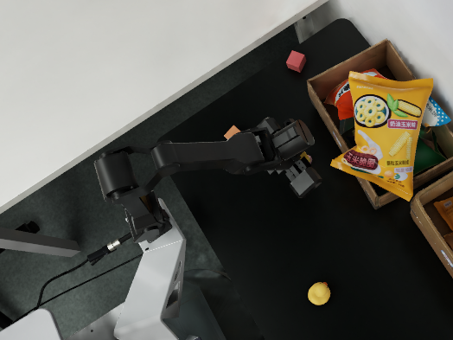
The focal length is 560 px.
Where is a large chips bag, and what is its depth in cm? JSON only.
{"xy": [382, 151], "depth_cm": 109.3}
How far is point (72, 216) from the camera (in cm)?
214.9
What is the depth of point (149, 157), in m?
2.16
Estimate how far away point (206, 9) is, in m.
1.43
